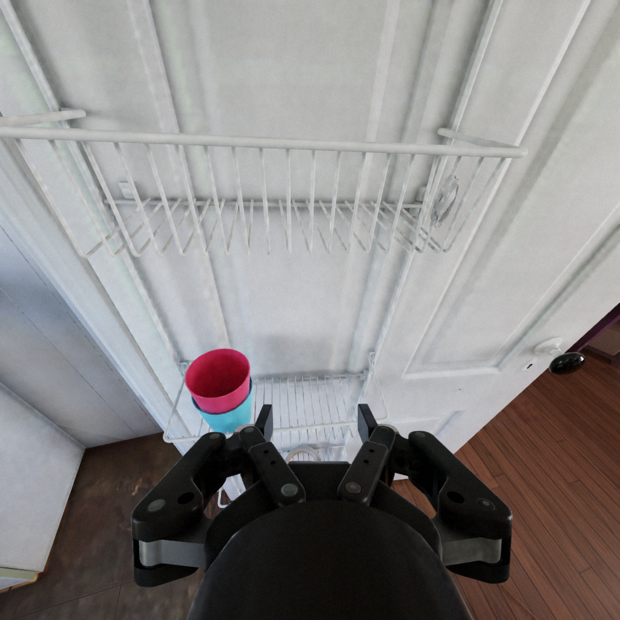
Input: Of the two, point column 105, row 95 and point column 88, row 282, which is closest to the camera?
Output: Point column 105, row 95.
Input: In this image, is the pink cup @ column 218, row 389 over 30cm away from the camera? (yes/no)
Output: Yes.
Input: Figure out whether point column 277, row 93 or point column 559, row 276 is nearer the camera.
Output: Point column 277, row 93.
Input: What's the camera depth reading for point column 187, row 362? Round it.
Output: 39cm.
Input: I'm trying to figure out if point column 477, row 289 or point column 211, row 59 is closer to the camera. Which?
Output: Point column 211, row 59.
